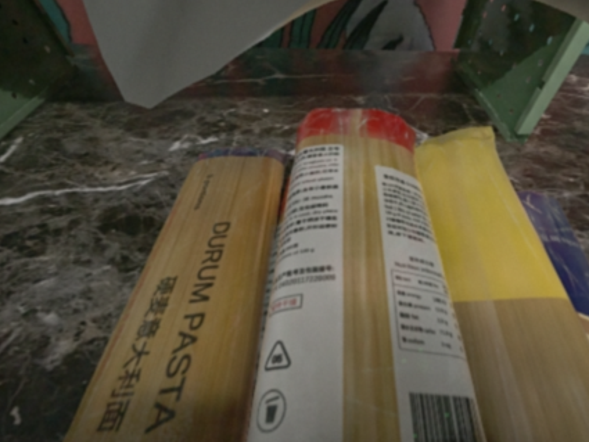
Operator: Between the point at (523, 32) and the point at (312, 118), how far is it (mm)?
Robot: 231 mm
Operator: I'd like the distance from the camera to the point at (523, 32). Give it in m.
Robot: Close to 0.23 m.
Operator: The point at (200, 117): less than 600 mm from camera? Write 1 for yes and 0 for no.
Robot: 1
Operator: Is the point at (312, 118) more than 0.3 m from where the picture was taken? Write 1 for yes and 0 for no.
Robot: 0
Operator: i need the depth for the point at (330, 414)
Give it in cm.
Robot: Maybe 7 cm.
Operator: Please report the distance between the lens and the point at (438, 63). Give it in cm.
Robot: About 36 cm from the camera.
